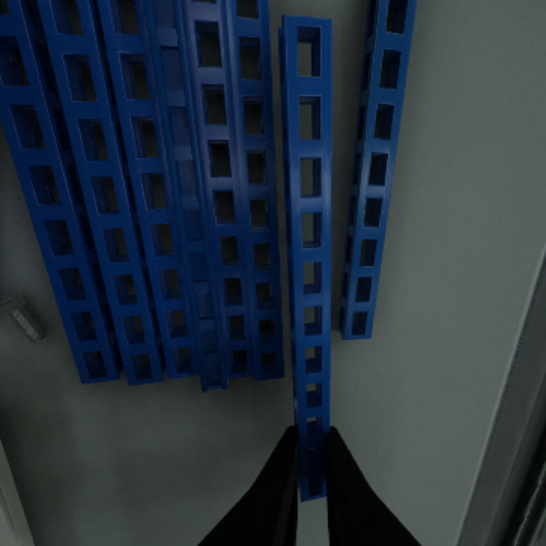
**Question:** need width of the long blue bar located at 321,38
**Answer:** ~10 mm.

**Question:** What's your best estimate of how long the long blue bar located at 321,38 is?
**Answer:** ~126 mm.

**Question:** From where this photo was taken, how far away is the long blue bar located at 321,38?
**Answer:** ~61 mm.

